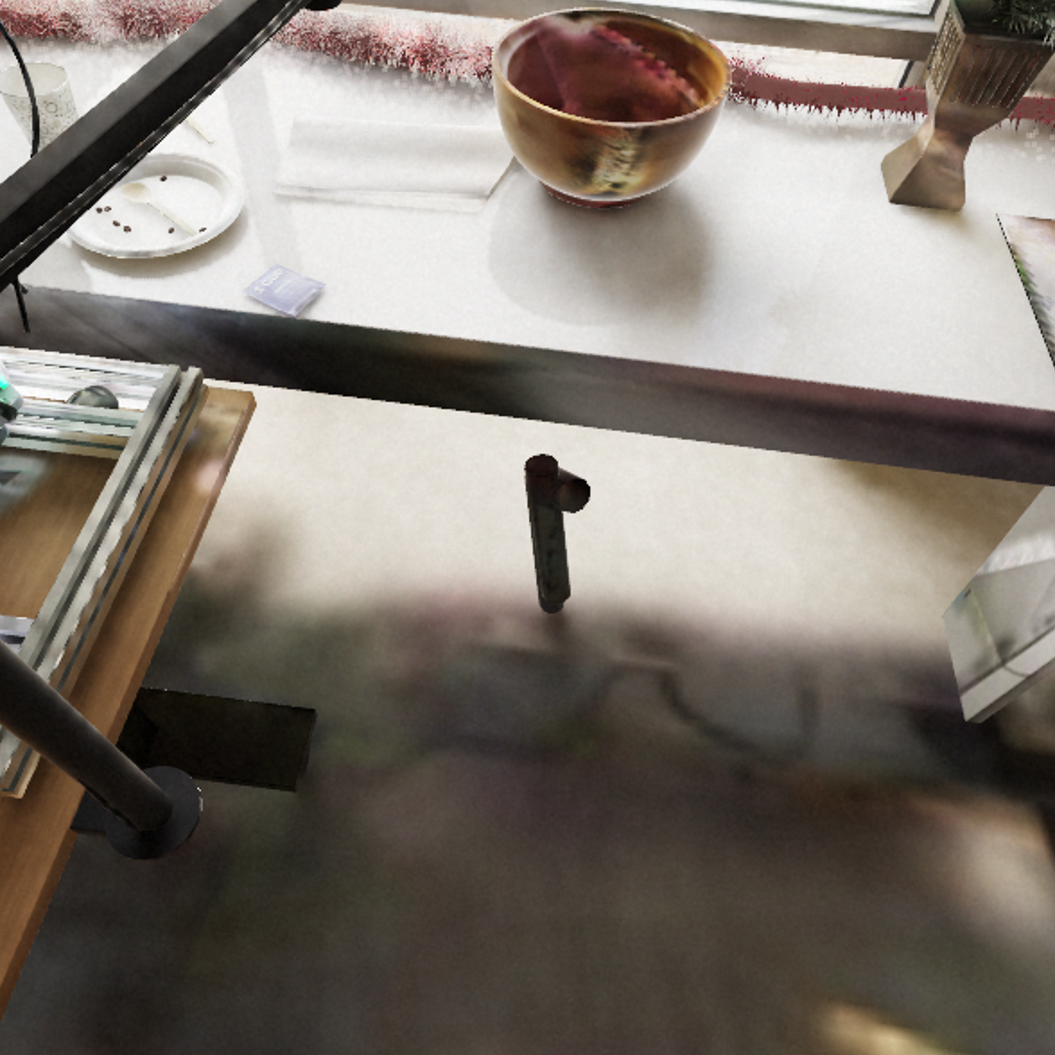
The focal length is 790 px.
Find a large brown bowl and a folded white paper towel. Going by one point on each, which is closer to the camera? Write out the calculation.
Large brown bowl: at (569, 124), depth ≈ 92.3 cm
Folded white paper towel: at (465, 162), depth ≈ 110.1 cm
Depths: 92.3 < 110.1
Answer: large brown bowl
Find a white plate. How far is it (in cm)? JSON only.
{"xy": [198, 189], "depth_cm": 105.9}
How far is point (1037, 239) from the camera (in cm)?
106.4
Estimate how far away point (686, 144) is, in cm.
96.3
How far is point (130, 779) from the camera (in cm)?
57.6
